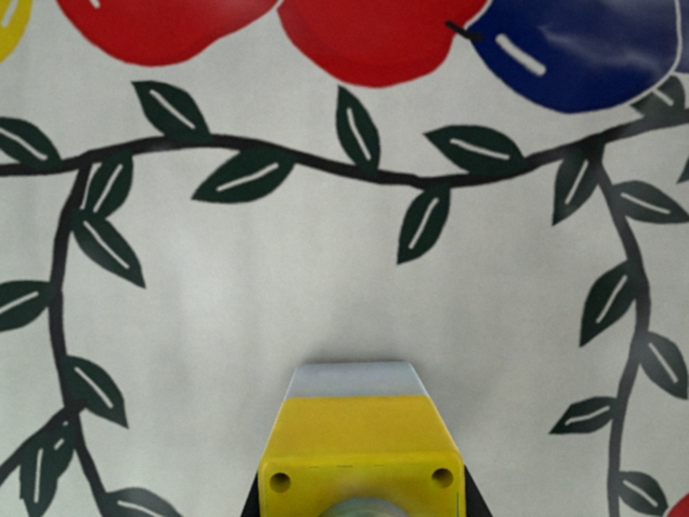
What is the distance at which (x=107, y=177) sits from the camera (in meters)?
0.142

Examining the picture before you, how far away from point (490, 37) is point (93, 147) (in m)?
0.225

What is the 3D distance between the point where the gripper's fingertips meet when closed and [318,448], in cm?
4.7

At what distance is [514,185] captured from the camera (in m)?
0.146

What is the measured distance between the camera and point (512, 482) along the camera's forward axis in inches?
6.25

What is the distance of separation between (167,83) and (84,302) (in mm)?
133

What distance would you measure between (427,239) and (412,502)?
0.378 feet

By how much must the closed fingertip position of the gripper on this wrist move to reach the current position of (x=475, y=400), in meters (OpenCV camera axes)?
(0.072, -0.015, 0.037)

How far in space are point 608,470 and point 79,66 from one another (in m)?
0.387

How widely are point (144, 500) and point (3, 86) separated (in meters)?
0.248

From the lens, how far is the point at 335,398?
0.389 feet

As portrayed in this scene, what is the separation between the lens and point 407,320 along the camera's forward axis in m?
0.153

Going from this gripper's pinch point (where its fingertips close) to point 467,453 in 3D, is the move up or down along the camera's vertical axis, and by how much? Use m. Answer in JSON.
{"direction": "down", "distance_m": 0.018}

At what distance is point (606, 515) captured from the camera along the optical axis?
16.0cm

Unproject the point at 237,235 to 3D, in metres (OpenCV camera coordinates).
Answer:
(-0.061, -0.013, 0.148)

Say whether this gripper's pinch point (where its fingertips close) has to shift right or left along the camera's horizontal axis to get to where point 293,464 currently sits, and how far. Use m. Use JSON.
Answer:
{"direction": "left", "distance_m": 0.023}

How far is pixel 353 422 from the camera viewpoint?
0.337ft

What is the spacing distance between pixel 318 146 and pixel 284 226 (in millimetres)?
49

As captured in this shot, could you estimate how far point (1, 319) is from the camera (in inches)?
5.86

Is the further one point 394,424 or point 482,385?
point 482,385

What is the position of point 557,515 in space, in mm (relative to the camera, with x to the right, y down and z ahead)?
(131, 158, 160)

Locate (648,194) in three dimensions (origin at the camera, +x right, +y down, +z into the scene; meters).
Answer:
(0.174, -0.037, 0.149)

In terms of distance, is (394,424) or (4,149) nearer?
(394,424)

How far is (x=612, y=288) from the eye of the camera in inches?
5.90
